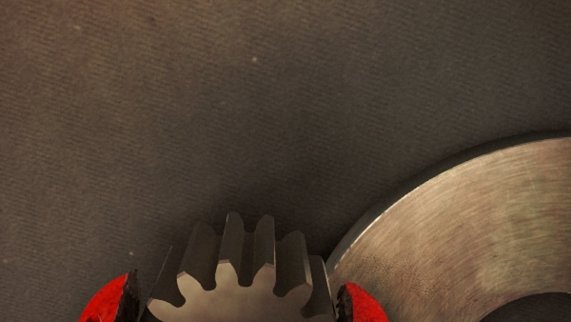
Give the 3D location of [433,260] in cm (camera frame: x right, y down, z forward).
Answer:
(3.9, 2.6, 13.3)

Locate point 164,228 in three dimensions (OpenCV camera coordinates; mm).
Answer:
(-33, 18, 135)

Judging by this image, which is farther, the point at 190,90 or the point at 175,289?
the point at 190,90

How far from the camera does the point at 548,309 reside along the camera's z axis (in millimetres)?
149

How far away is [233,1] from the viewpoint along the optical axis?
0.119 m

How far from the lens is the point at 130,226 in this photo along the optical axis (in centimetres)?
13.5

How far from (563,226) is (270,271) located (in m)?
0.083

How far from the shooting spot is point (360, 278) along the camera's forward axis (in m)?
0.134

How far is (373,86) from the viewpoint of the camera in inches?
4.99

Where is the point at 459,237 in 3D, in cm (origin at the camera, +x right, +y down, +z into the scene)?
(4.5, 2.0, 13.1)

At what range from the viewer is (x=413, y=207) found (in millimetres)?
128

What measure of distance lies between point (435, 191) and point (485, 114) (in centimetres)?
2.4

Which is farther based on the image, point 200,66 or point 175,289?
point 200,66

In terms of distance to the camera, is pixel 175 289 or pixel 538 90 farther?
pixel 538 90

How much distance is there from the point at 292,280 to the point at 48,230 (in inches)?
2.95

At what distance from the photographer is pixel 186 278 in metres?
0.095

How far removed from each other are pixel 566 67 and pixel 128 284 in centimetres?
11.6

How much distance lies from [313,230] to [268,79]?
43mm

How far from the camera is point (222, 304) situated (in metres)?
0.097

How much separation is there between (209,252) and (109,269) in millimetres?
45

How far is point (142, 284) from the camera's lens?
140 millimetres
